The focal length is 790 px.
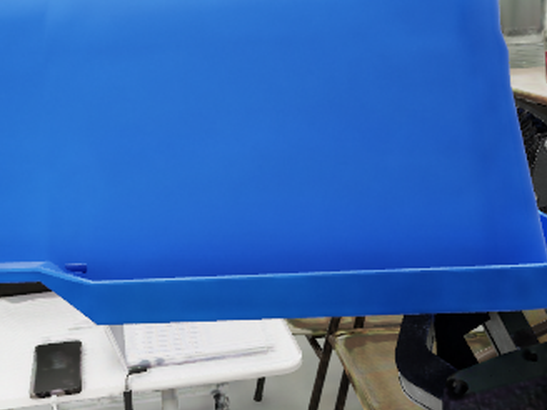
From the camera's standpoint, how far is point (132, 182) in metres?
0.178

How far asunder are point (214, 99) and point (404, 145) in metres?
0.044

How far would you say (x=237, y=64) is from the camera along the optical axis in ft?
0.585

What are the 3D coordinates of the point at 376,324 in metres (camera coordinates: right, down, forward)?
(0.257, 0.300, 2.016)

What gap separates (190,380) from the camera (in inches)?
46.91

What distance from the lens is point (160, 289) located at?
0.542 ft

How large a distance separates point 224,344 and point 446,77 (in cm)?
112.1

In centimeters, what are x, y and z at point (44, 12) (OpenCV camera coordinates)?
(-5.4, -4.5, 18.0)

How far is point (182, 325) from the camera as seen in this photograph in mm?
1329

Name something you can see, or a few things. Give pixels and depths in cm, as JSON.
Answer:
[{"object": "black phone", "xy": [47, 382], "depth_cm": 115.9}, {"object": "chair", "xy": [382, 382], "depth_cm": 170.9}, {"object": "blue bin", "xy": [190, 202], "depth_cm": 17.8}]

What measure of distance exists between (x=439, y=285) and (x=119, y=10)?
9.4 centimetres

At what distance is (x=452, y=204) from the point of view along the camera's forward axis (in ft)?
0.581

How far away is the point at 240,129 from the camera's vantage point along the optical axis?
0.178m

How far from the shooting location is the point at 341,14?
0.178 metres

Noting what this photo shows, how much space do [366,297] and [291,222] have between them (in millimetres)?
24
